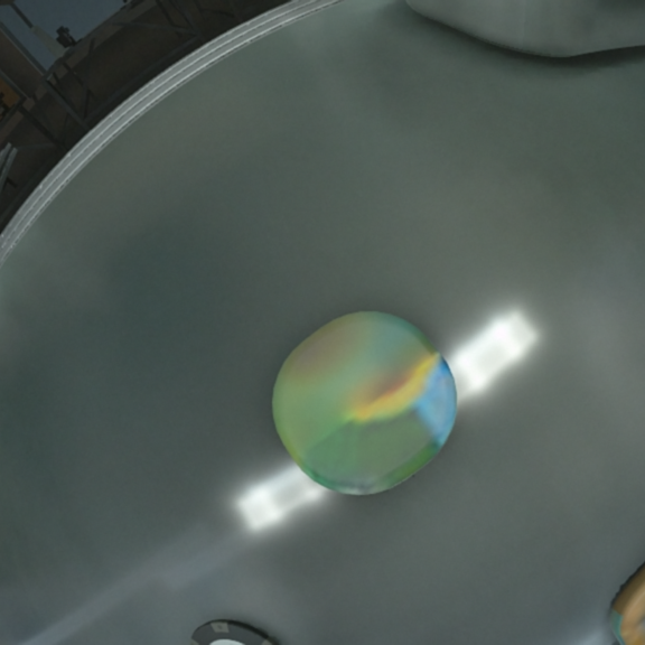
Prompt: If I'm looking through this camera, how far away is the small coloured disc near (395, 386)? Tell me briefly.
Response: It's roughly 8.1 centimeters from the lens.

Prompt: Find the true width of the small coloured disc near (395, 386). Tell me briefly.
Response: Best guess: 4.6 centimeters.

